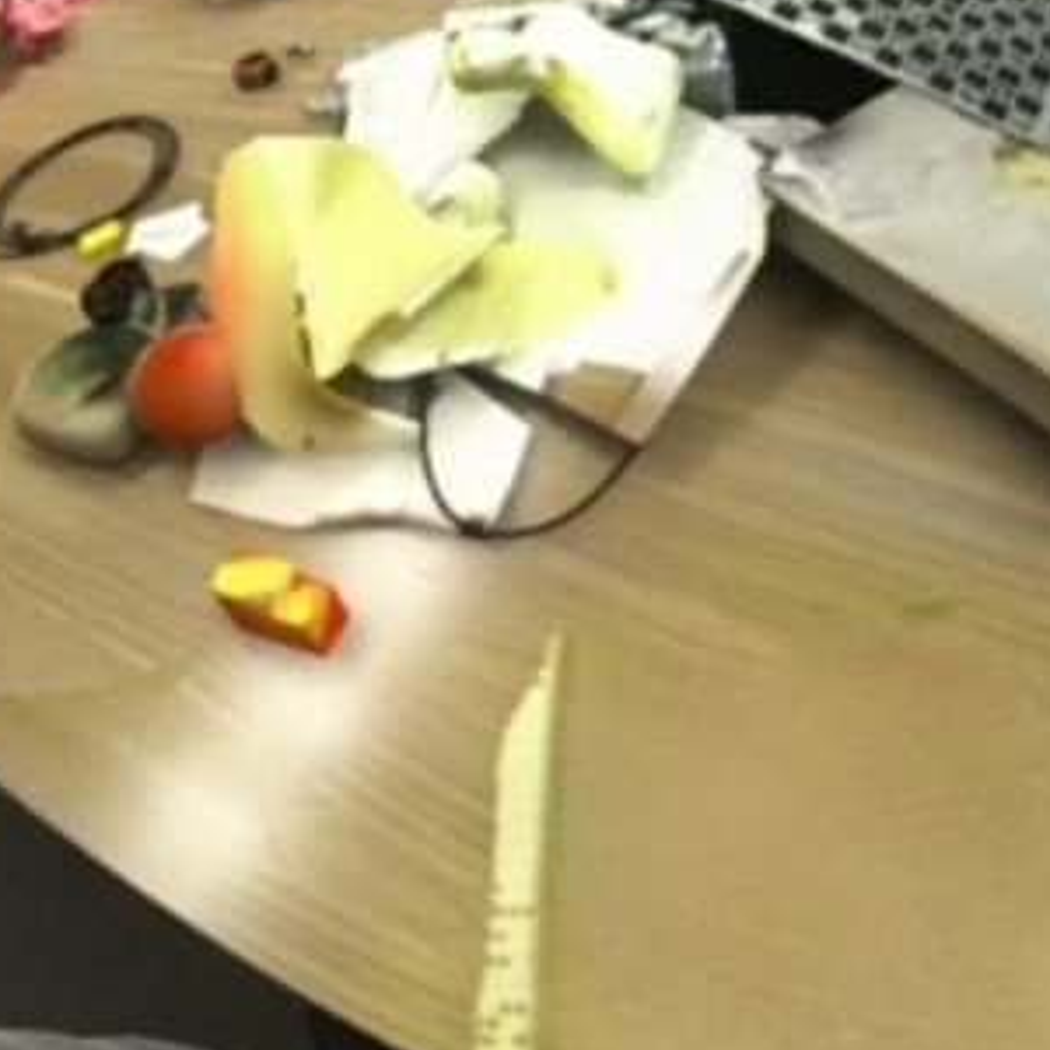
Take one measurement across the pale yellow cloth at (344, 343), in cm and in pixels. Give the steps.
Actual size ≈ 17.2 cm
Edges: (294, 454), (411, 199)
Size in pixels = √((411 - 294)² + (454 - 199)²) = 281 px
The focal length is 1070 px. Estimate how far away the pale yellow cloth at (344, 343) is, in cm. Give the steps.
Distance = focal length · actual size / size in pixels = 1070 · 17.2 / 281 = 65.5 cm
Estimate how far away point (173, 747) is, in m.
0.51
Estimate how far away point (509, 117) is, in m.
0.78
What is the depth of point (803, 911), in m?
0.42
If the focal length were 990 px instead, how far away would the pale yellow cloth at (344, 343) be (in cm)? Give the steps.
Distance = focal length · actual size / size in pixels = 990 · 17.2 / 281 = 60.6 cm
